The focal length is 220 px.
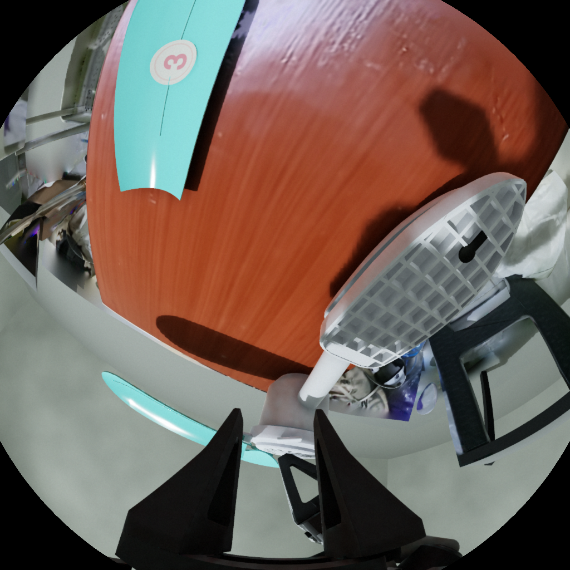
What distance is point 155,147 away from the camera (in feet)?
0.362

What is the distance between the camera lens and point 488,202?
2.64 inches

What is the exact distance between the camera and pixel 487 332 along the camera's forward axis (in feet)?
1.242

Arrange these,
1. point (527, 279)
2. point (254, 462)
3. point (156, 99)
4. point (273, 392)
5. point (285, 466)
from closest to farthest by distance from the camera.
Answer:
point (156, 99) → point (285, 466) → point (273, 392) → point (254, 462) → point (527, 279)

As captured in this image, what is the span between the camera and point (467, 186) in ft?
0.247

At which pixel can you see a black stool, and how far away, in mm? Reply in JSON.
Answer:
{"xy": [531, 298], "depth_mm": 301}

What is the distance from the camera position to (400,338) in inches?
5.03

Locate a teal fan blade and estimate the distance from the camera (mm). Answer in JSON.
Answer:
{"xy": [159, 65], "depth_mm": 73}

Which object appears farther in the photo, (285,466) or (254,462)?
(254,462)

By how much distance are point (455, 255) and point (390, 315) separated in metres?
0.054

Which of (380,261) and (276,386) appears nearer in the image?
(380,261)

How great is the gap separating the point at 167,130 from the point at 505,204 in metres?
0.193

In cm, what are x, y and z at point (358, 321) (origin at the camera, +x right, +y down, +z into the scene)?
(4.6, 2.3, 13.4)

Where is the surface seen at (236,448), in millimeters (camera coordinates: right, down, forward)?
(-23, 79, 86)

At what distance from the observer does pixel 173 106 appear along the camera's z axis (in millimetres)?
94

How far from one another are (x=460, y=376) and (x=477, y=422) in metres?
0.132

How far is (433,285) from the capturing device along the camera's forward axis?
100mm

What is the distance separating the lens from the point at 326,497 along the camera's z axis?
0.067m

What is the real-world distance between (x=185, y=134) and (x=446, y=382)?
0.680m
